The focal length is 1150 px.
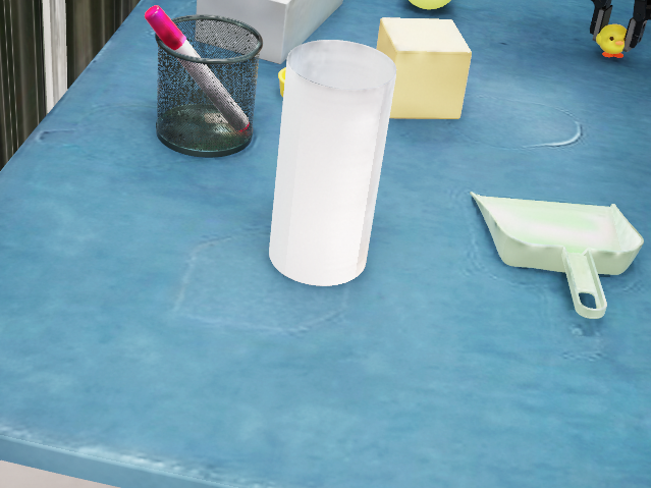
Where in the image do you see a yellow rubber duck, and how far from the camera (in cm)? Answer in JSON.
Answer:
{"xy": [611, 48], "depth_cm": 122.7}

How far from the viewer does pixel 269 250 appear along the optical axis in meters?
0.871

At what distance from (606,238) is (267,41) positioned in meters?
0.398

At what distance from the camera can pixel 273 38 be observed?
113.0 centimetres

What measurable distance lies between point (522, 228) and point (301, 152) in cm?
23.8

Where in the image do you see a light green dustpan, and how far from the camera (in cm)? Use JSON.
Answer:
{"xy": [532, 229], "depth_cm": 94.2}

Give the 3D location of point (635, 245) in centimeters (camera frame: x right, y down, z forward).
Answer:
(24.5, 0.1, 90.9)

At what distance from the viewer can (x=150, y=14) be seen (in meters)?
0.931

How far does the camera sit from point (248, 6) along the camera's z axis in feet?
3.687

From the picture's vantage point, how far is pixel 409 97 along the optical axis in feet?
3.490

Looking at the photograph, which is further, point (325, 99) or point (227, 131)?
point (227, 131)

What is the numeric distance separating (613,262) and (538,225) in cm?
8.3

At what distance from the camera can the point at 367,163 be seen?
2.617 ft

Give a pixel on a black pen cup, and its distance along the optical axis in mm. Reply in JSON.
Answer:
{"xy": [195, 129], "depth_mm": 1013}

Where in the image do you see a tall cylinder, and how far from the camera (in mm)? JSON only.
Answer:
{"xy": [312, 199], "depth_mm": 806}

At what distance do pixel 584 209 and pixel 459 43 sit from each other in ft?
0.659

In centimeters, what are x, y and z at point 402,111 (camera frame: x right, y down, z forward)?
(7.2, -12.4, 107.1)

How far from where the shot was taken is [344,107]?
76.3cm

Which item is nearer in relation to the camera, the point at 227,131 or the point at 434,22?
the point at 227,131

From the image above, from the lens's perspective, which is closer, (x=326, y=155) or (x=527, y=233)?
(x=326, y=155)

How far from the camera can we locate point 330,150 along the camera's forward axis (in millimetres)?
782
